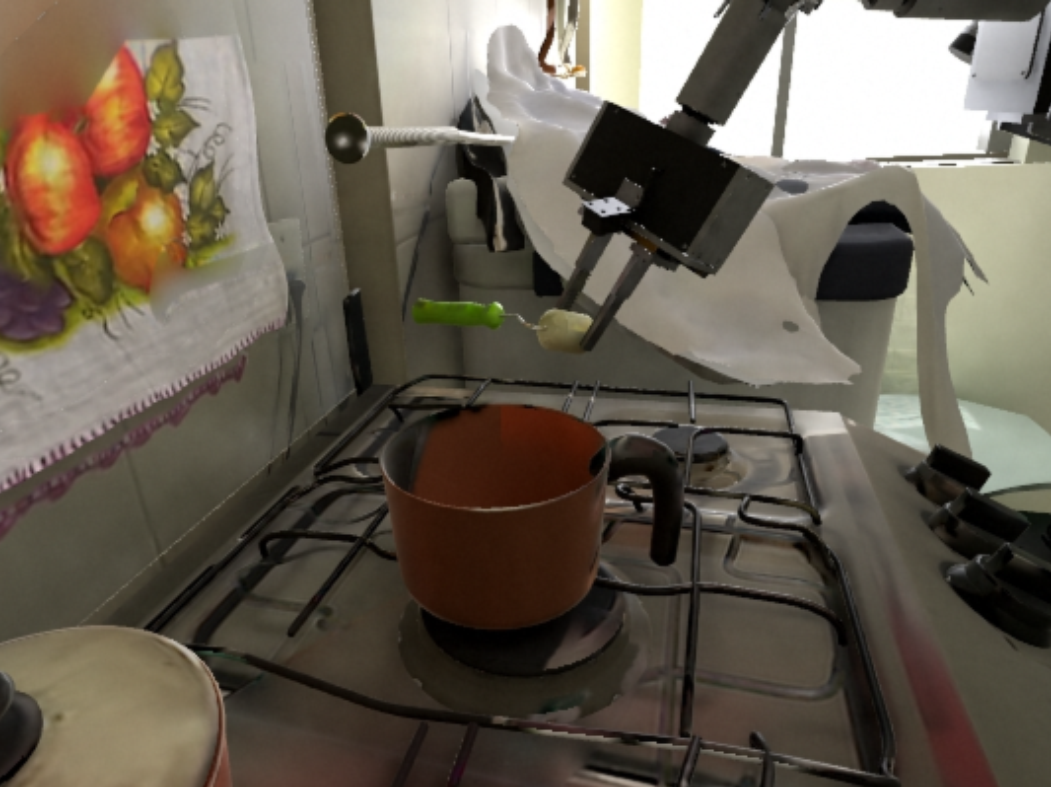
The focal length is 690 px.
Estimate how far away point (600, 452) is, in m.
0.429
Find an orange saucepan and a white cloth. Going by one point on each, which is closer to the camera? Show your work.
Orange saucepan: pixel (482, 513), depth ≈ 36.9 cm
White cloth: pixel (764, 271), depth ≈ 80.2 cm
Compare the depths: 36.9 < 80.2
Answer: orange saucepan
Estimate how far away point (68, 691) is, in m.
0.275
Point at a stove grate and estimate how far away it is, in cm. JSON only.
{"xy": [637, 391], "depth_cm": 78.4}
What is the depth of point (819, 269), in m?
0.829
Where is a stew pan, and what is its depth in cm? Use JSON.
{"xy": [219, 774], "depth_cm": 26.3}
